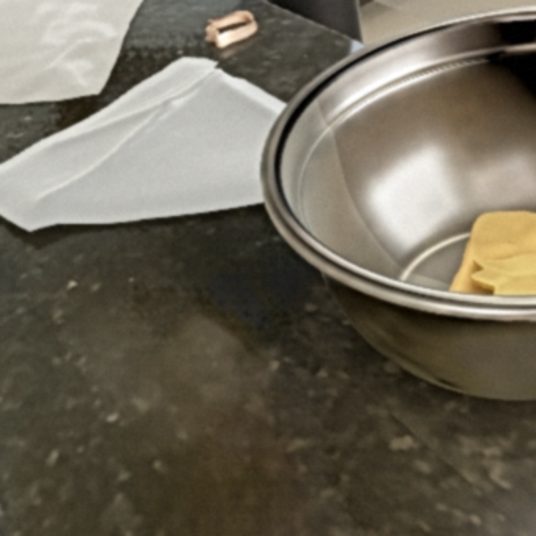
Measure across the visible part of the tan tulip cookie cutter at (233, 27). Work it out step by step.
True size ~ 5.0 cm
Edges: (206, 36), (255, 21)
Size in the image = sqrt((255 - 206)**2 + (36 - 21)**2) = 51 px
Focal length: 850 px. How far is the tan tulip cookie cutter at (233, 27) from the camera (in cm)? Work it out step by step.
Distance from the camera = focal length * true size / size in the image = 850 * 5.0 / 51 = 83.3 cm
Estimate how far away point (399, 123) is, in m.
0.539
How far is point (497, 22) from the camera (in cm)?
51.1
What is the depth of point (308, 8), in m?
1.161
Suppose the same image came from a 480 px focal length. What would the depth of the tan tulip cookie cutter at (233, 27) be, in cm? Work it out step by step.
Distance from the camera = focal length * true size / size in the image = 480 * 5.0 / 51 = 47.1 cm
